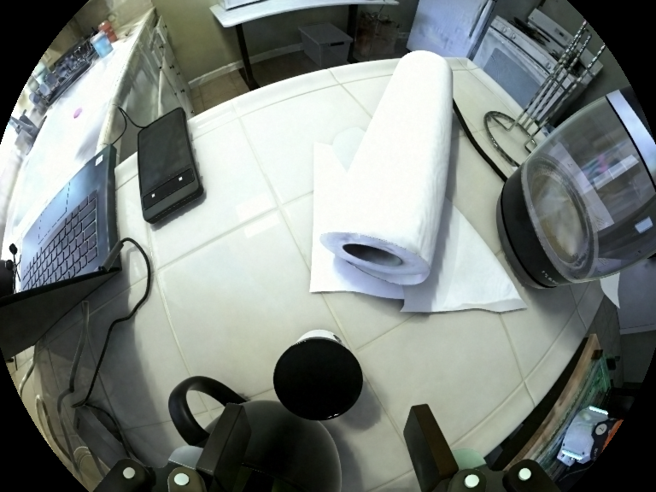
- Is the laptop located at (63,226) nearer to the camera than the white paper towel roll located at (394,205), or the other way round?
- The white paper towel roll
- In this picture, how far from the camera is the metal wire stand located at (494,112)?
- About 286 mm
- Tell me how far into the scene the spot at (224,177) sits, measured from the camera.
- About 238 mm
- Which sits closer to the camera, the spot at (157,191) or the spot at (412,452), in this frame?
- The spot at (412,452)
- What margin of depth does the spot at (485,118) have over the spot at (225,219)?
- About 54 mm
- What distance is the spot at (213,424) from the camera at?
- About 107 mm
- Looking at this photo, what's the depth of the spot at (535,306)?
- About 202 mm
